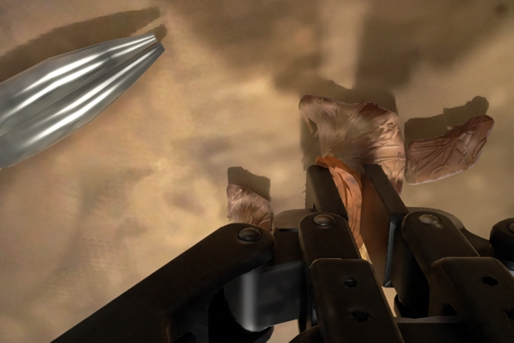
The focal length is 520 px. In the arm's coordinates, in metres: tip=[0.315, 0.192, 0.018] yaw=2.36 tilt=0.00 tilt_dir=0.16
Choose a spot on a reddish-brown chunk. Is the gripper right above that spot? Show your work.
Reddish-brown chunk: at (428, 155)
Going straight down, the gripper lands at: (338, 183)
Error right in the picture ≈ 0.031 m
Error up in the picture ≈ 0.007 m
Picture right, in the arm's axes = (cos(yaw), sin(yaw)) = (cos(2.36), sin(2.36)) = (-0.710, 0.704)
Picture up, in the arm's axes = (-sin(yaw), cos(yaw)) = (-0.704, -0.710)
Move = error right × picture right + error up × picture up = 0.031 × (-0.710, 0.704) + 0.007 × (-0.704, -0.710) = (-0.027, 0.017) m
Goal = tip + move = (0.315, 0.192) + (-0.027, 0.017) = (0.288, 0.209) m
Length of the move = √((-0.027)² + 0.017²) = 0.032 m
Lined up (within 0.02 m)? 0.032 ≥ 0.02, so no
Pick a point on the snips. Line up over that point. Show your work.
Snips: at (32, 102)
Going straight down, the gripper lands at: (338, 183)
Error right in the picture ≈ -0.099 m
Error up in the picture ≈ 0.029 m
Picture right, in the arm's axes = (cos(yaw), sin(yaw)) = (cos(2.36), sin(2.36)) = (-0.710, 0.704)
Picture up, in the arm's axes = (-sin(yaw), cos(yaw)) = (-0.704, -0.710)
Move = error right × picture right + error up × picture up = -0.099 × (-0.710, 0.704) + 0.029 × (-0.704, -0.710) = (0.050, -0.090) m
Goal = tip + move = (0.315, 0.192) + (0.050, -0.090) = (0.365, 0.102) m
Length of the move = √(0.050² + (-0.090)²) = 0.103 m
Lined up to begin with (within 0.02 m)? 0.103 ≥ 0.02, so no
